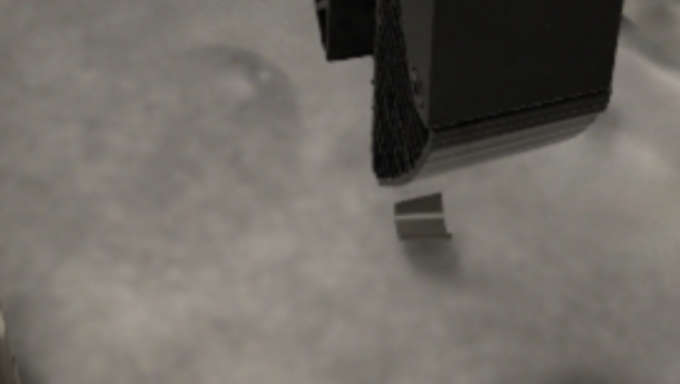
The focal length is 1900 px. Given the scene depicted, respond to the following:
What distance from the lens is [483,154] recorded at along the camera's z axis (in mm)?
270

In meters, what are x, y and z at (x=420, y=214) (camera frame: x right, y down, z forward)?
(0.015, 0.004, 0.343)

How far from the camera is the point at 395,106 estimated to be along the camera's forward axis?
0.907ft

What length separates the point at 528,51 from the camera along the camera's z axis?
24.5cm

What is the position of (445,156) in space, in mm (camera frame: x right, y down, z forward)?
(15, -5, 264)

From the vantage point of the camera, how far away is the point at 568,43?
24.6cm

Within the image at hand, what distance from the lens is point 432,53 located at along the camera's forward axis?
24.1cm

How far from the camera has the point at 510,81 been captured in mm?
249

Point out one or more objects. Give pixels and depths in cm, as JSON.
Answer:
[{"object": "valve keeper", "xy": [427, 209], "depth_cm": 34.3}]

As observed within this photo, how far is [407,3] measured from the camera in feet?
0.81

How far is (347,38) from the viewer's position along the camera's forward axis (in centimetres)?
31.0
